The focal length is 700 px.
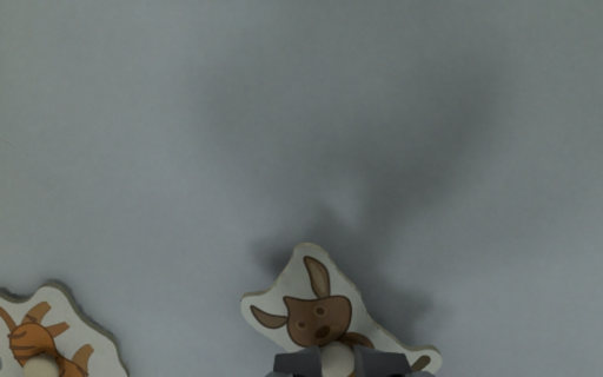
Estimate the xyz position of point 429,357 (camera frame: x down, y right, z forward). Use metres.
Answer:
(0.056, 0.042, 0.233)

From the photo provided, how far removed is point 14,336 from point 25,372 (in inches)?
0.55

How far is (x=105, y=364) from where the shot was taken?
26.6 centimetres

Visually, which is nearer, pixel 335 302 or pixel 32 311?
pixel 335 302

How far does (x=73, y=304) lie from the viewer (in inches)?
10.11

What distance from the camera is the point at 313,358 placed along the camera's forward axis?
7.52 inches

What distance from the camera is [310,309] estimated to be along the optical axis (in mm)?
226

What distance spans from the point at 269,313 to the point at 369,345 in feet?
0.115

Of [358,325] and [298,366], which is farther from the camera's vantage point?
[358,325]

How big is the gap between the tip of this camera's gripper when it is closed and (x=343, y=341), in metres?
0.005

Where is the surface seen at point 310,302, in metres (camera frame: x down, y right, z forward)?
(0.036, 0.003, 0.225)

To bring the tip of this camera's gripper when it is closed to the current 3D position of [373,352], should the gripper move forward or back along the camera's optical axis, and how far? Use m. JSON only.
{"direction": "back", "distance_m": 0.034}

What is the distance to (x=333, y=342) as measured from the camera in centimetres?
23.1

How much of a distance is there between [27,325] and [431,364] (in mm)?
146

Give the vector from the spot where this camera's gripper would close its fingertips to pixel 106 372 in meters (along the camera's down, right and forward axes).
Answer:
(0.016, -0.085, 0.036)

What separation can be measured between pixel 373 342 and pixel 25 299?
0.127 meters

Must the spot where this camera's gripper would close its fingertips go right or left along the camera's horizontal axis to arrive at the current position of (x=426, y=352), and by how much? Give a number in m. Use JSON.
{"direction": "right", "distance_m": 0.030}

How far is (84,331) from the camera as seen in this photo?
260 millimetres

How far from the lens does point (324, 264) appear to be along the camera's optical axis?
22.0cm

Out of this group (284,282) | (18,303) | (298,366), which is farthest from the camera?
(18,303)

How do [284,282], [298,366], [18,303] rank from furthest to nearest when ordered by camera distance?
[18,303] → [284,282] → [298,366]

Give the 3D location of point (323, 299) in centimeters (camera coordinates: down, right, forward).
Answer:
(3.6, 0.7, 22.5)

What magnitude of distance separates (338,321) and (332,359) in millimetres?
13

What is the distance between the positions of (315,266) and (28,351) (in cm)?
12.0

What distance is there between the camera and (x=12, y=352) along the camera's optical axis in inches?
10.38

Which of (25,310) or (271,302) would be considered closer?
(271,302)

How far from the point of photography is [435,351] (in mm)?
232
